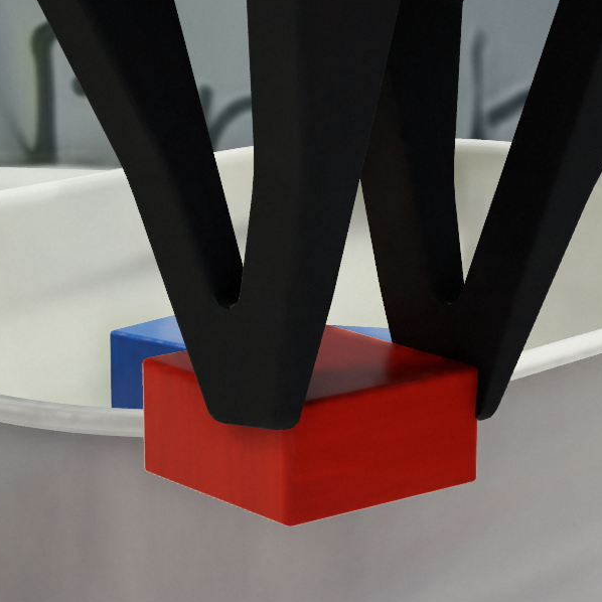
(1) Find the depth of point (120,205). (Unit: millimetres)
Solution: 589 mm
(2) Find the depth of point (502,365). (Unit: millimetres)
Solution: 324 mm
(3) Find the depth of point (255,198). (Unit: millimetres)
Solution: 300 mm
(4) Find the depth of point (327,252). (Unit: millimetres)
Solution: 298 mm
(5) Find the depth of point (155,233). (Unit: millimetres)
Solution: 317 mm
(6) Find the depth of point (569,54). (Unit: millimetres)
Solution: 315 mm
